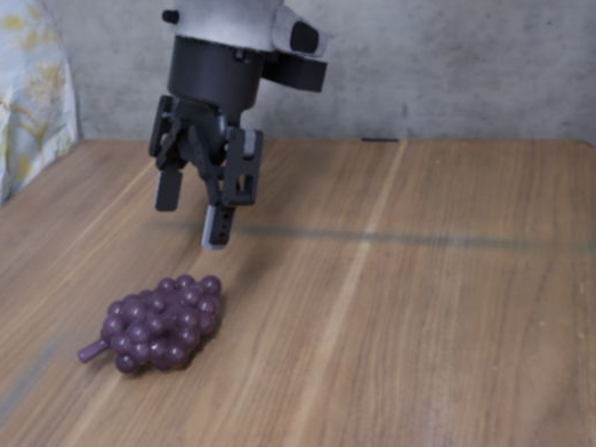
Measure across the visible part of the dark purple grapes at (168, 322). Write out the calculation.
Actual span ≈ 12.7 cm
Endpoints: (83, 363), (216, 300)
Apparent span = sqrt((216 - 83)^2 + (363 - 300)^2) = 147 px
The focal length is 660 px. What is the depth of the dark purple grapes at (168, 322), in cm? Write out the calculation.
Distance = focal length * actual span / apparent span = 660 * 12.7 / 147 = 57.0 cm
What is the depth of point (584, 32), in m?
0.72
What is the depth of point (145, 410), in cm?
54.1
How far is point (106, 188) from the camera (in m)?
0.91
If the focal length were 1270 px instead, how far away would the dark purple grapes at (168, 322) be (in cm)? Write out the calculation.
Distance = focal length * actual span / apparent span = 1270 * 12.7 / 147 = 109.7 cm
